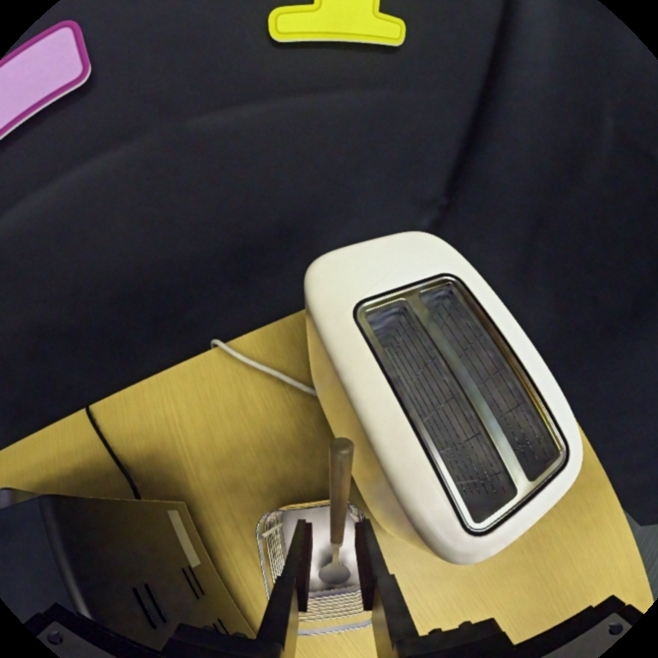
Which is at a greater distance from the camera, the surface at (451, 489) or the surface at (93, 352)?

The surface at (93, 352).

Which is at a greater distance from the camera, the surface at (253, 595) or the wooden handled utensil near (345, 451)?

The surface at (253, 595).

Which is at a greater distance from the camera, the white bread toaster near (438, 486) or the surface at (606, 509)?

The surface at (606, 509).

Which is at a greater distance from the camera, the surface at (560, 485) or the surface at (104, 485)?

The surface at (104, 485).

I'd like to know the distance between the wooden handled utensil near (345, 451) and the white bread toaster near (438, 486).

51 mm.

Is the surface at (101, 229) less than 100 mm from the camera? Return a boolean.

False

